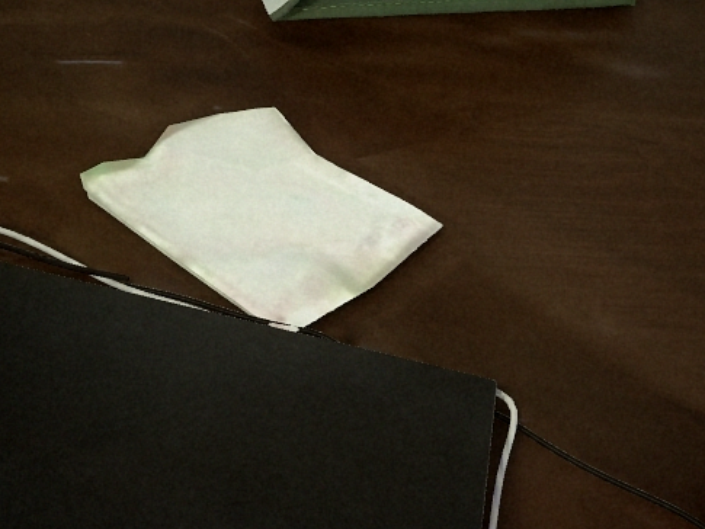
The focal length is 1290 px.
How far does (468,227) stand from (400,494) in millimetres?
268

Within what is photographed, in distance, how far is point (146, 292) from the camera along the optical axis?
70.5 centimetres

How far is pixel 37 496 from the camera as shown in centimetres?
50.5

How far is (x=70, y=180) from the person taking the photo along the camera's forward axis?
77.2 cm

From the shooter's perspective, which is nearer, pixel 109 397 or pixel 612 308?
pixel 109 397

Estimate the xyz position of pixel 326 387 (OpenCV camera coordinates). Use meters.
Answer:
(-0.013, 0.060, 0.628)

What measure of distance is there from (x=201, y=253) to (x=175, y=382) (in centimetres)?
13.9

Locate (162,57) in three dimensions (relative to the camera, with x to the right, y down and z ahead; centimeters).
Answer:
(-13.0, -14.1, 87.8)

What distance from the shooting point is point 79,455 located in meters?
0.536

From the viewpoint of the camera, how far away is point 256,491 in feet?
1.759

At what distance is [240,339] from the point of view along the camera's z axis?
0.656m

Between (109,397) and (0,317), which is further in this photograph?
(0,317)

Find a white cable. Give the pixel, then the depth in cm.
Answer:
(512,409), 66.7 cm

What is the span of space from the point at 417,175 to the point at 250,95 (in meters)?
0.130

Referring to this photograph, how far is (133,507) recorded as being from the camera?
510 mm

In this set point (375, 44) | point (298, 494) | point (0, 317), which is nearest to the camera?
point (298, 494)

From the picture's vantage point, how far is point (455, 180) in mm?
819

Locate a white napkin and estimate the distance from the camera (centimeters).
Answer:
[305,217], 76.3 centimeters

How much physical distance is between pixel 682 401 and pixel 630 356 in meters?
0.039
